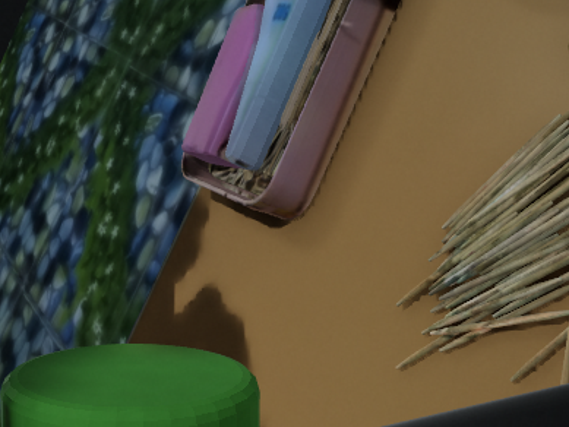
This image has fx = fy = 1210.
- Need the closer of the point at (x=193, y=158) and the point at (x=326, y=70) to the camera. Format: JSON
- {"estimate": "point at (x=326, y=70)"}
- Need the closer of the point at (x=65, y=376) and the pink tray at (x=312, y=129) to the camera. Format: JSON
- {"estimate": "point at (x=65, y=376)"}
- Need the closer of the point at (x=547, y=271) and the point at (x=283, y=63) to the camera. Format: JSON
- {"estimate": "point at (x=547, y=271)"}
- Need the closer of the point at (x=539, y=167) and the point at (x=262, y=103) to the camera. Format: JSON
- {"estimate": "point at (x=539, y=167)"}
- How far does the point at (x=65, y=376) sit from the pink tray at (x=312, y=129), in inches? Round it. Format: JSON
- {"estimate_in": 12}
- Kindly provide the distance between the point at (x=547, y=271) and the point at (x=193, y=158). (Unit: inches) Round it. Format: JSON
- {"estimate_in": 8}
